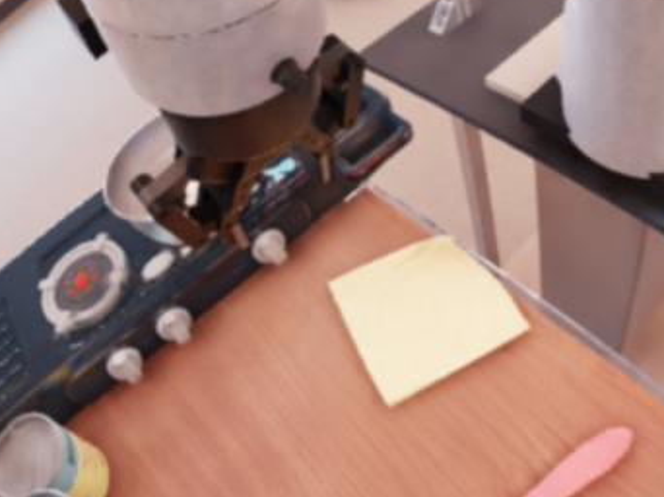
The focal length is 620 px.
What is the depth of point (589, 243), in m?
0.75
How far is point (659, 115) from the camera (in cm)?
36.8
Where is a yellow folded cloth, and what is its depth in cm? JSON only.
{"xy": [400, 315], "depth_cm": 40.2}
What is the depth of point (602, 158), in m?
0.42
